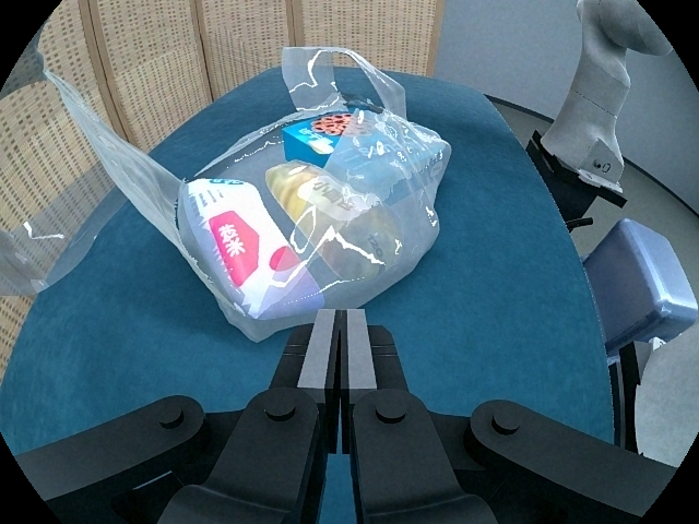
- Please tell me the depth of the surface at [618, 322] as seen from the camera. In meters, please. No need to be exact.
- 0.27 m
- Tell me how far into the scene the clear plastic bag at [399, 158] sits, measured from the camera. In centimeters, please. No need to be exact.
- 24 cm
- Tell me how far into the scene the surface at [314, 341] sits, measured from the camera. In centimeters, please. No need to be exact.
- 6 cm
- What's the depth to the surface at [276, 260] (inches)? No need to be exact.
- 7 in
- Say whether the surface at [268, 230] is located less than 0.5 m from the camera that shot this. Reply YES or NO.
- YES
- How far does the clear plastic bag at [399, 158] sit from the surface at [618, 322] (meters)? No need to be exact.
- 0.44 m
